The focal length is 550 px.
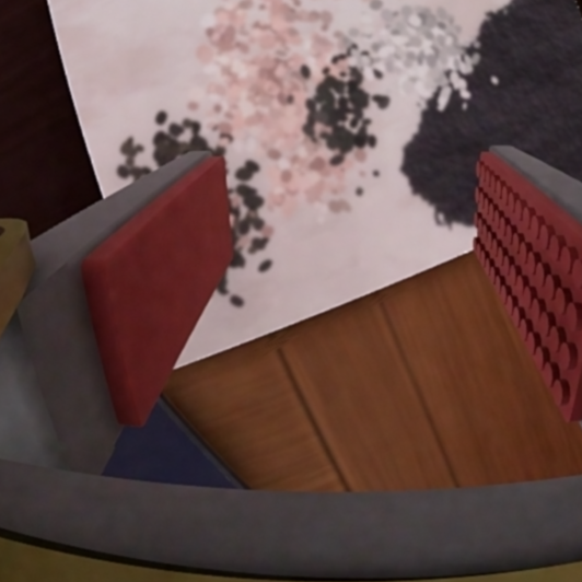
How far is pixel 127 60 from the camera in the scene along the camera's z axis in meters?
0.172

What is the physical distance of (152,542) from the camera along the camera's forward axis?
0.072 feet

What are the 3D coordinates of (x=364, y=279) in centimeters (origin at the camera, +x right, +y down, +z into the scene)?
(2.6, -0.4, 19.1)

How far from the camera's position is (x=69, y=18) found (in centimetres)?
16.7

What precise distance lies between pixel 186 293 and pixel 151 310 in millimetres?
15

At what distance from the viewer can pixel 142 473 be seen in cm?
19.5

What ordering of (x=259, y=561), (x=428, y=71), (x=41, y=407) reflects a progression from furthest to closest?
(x=428, y=71) > (x=41, y=407) > (x=259, y=561)

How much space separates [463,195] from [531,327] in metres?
0.131

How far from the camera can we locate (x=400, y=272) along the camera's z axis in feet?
0.632

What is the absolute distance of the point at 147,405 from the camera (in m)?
0.065

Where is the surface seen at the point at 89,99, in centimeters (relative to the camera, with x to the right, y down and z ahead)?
(-7.1, -6.4, 17.2)

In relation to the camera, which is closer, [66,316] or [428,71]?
[66,316]

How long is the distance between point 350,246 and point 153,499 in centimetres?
16.9

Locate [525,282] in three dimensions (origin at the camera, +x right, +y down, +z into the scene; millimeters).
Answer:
(33, -1, 72)

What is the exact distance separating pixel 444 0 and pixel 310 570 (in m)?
0.208

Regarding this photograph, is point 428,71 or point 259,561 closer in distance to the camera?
point 259,561

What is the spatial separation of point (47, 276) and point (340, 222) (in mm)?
147

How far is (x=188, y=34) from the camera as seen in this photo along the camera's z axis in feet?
0.567

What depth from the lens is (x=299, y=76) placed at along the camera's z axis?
17.9cm

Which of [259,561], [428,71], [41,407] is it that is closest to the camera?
[259,561]

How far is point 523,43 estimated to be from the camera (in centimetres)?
18.6
